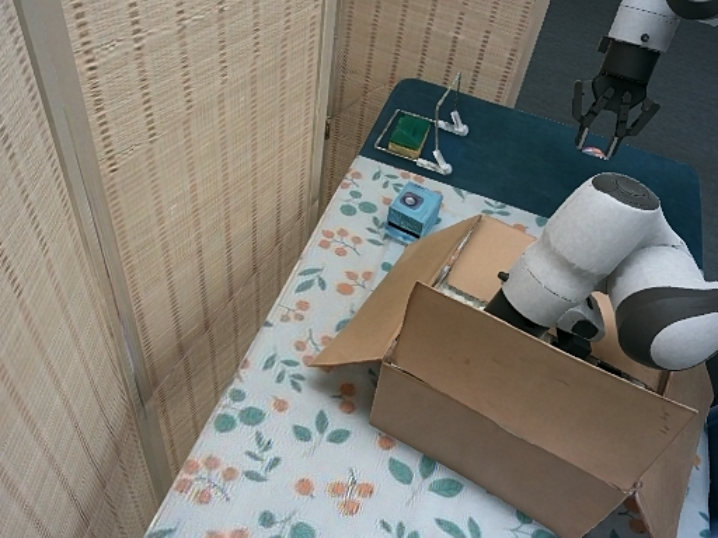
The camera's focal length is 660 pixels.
In the real scene, the small blue box located at (408, 227) and point (338, 408) are separated by 14.3 inches, point to point.
Seen from the camera, the cardboard box located at (588, 463) lies at a depth of 29.4 inches.
Judging by eye, the metal wire stand located at (456, 118) is 55.3 inches from the camera.
The distance from the camera to point (620, 160) is 57.0 inches.
As the crow flies, the cardboard box located at (588, 463) to the metal wire stand located at (456, 118) is 33.7 inches.
The direct distance between point (225, 513) and point (620, 160) works out to 43.6 inches.
The camera sees the small blue box located at (408, 227) at a depth of 46.1 inches.
